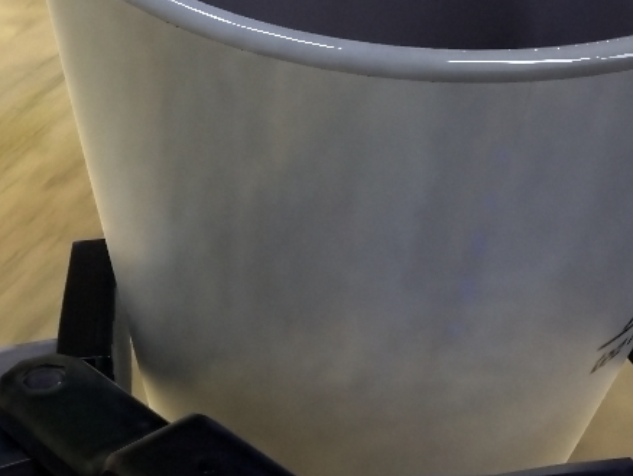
What's the distance to the spot at (168,78) from the camera position in cm? Tell me briefly.
Answer: Roughly 8.8 cm.
What's the distance to the spot at (406,415) from the camera position in cm? Tell me briefly.
Answer: Roughly 11.8 cm.
What's the distance to the spot at (376,232) from the camera position in cm? Tell me briefly.
Answer: Roughly 9.3 cm.
What's the distance to the spot at (376,117) from the camera position in cm? Tell me briefly.
Answer: Roughly 8.2 cm.
What's the distance to the spot at (308,439) from the camera position in cm? Tell me briefly.
Answer: Roughly 12.5 cm.
What's the distance to the spot at (490,187) from the camera position in cm? Tell me briefly.
Answer: Roughly 8.8 cm.
What is the depth value of the spot at (484,214) in cm? Tell me briefly.
Answer: Roughly 9.1 cm.
